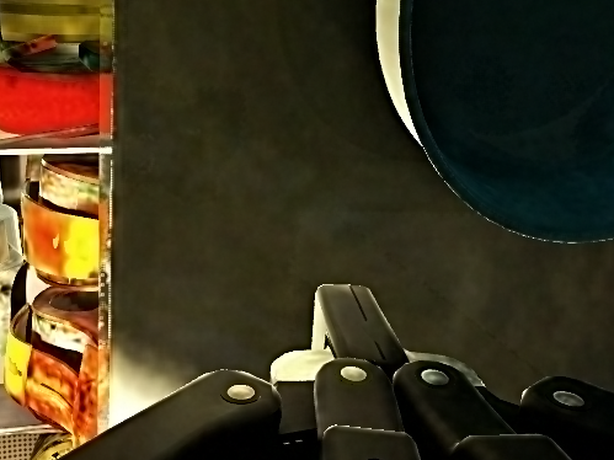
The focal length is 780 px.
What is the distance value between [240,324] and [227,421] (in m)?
0.124

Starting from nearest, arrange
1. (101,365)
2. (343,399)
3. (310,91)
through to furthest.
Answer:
(343,399) → (310,91) → (101,365)

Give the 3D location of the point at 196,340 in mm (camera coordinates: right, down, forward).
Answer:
(-33, 33, 229)

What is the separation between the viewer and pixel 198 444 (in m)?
0.104

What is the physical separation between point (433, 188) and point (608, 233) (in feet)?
0.161

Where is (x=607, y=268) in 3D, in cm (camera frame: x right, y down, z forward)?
(9.7, 1.3, 27.4)

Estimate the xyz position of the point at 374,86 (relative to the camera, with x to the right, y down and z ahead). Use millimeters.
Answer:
(18, -40, 222)

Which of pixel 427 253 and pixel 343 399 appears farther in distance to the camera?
pixel 427 253

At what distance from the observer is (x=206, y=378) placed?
0.119m

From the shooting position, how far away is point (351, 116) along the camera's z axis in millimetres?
222

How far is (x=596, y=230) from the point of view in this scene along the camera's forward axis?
21.2cm

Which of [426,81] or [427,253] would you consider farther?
[427,253]

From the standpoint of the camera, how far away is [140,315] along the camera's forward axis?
8.64 inches

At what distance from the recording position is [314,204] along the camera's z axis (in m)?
0.228

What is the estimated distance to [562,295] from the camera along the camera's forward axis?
27.2 cm

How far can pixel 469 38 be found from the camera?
22.2cm

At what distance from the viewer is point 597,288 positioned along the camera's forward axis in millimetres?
276

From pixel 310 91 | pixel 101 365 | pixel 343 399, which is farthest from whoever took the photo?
pixel 101 365

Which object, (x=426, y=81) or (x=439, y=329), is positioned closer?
(x=426, y=81)

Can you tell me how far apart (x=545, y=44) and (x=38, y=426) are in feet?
0.991

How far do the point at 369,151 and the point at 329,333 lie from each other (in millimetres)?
92

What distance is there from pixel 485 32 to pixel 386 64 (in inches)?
1.63

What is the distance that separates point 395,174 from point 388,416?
12.9 cm
